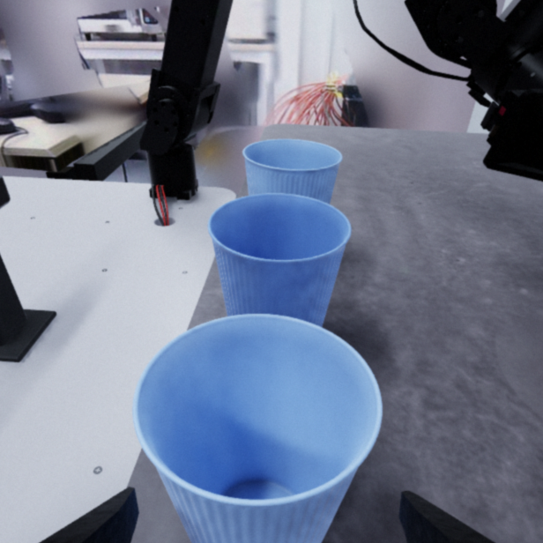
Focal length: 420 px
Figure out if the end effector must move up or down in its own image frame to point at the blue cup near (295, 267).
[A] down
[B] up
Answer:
B
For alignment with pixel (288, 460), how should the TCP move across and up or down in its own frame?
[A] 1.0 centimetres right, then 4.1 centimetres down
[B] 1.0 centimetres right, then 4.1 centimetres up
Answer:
A
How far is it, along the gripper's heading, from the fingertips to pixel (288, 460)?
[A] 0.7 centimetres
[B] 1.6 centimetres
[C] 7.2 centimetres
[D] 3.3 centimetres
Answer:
C
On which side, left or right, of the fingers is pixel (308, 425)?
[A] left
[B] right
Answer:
B
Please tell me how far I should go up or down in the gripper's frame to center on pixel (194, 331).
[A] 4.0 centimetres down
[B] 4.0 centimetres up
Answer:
B
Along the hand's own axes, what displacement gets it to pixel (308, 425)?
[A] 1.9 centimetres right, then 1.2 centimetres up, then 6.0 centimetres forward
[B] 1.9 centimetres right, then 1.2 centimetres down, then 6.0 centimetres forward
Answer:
B
